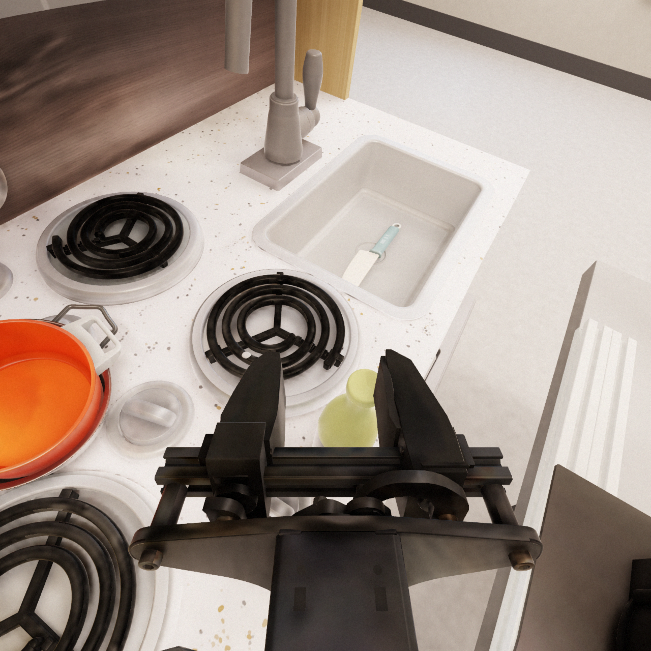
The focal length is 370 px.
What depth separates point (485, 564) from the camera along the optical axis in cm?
9.4

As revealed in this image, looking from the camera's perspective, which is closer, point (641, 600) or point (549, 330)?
point (641, 600)

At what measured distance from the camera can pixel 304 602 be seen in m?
0.074

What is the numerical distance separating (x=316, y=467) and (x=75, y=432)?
0.537ft

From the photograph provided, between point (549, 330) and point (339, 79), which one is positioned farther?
point (549, 330)

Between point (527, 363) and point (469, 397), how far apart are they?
0.748 ft

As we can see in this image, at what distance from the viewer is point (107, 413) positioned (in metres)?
0.245

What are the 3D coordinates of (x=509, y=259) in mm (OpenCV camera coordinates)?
(650, -235, 1302)

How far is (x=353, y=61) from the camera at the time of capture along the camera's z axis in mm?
508

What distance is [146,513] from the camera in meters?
0.203

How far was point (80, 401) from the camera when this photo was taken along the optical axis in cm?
23.7

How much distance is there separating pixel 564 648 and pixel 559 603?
0.018 metres

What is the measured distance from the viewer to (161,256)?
0.305m

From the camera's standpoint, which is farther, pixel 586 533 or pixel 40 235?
pixel 40 235

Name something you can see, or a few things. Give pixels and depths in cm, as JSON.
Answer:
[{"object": "metal pot", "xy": [17, 482], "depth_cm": 19.0}, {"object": "tap lever", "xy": [313, 86], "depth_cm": 39.4}, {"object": "stove knob", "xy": [162, 407], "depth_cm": 23.2}, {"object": "tap spout", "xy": [285, 11], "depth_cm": 30.8}, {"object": "toy knife", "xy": [355, 267], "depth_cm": 43.6}]

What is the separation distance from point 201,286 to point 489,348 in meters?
0.956

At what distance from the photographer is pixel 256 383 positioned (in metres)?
0.120

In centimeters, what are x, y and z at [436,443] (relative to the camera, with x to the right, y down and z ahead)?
(3.1, 3.3, 10.2)
